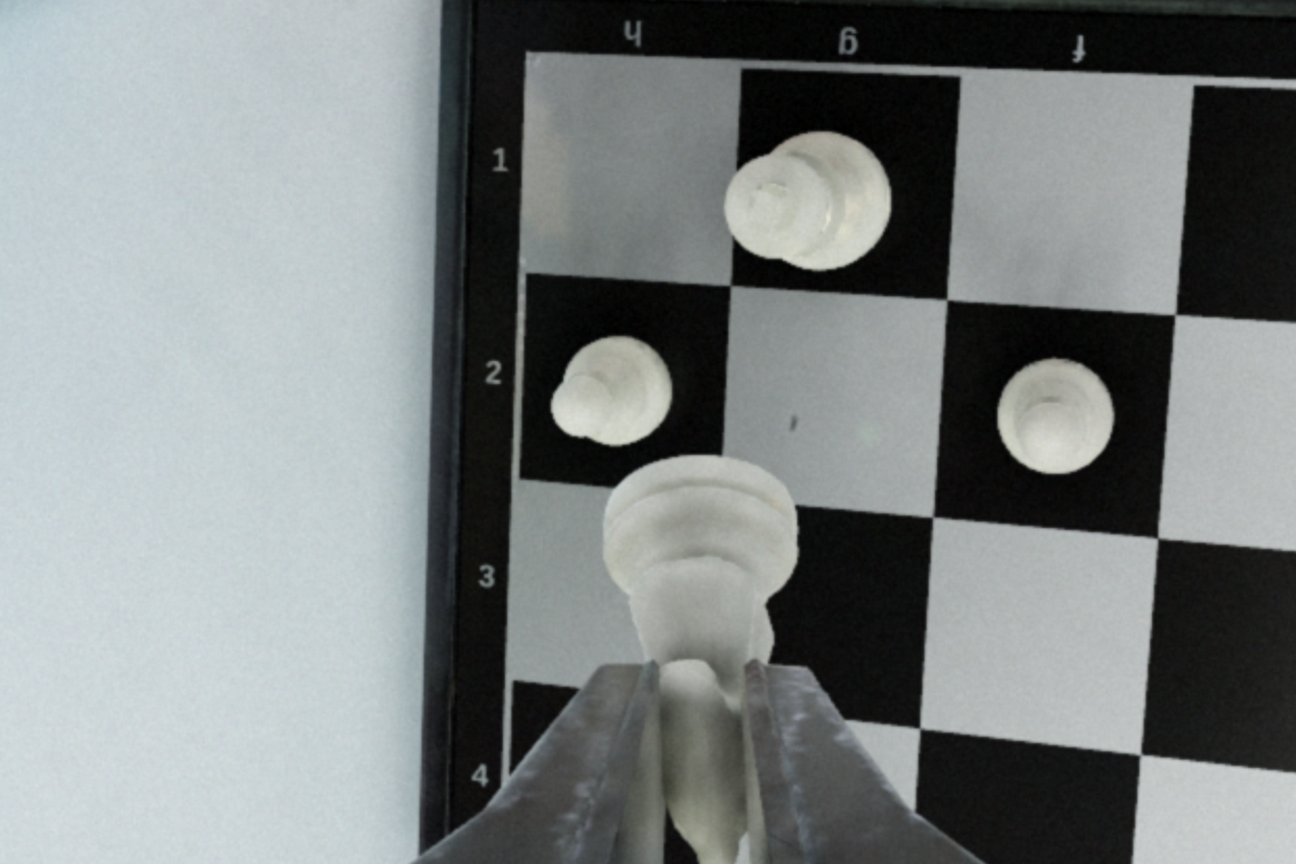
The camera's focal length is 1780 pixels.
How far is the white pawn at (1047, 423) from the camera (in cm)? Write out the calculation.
True size ~ 1.6 cm
Opposite edges: (1015, 456), (1096, 375)
Size in the image = sqrt((1096 - 1015)**2 + (456 - 375)**2) = 115 px
Distance = focal length * true size / size in the image = 1780 * 1.6 / 115 = 24.8 cm
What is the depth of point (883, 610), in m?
0.261
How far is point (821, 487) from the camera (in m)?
0.262
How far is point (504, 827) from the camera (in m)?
0.102
